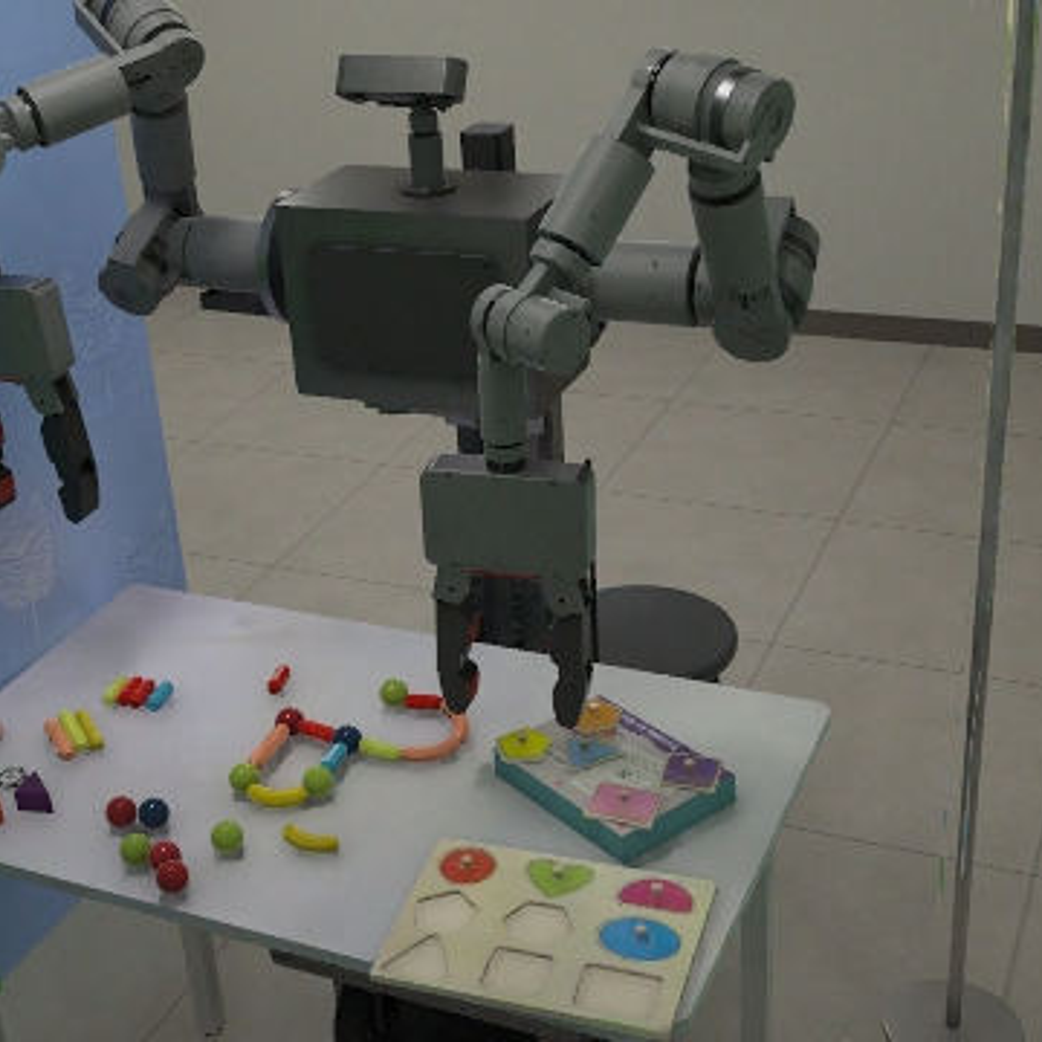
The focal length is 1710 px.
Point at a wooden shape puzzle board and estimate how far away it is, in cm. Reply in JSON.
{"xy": [461, 959], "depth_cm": 165.0}
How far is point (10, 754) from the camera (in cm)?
205.8
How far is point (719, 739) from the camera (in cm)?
196.4
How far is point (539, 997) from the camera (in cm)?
159.4
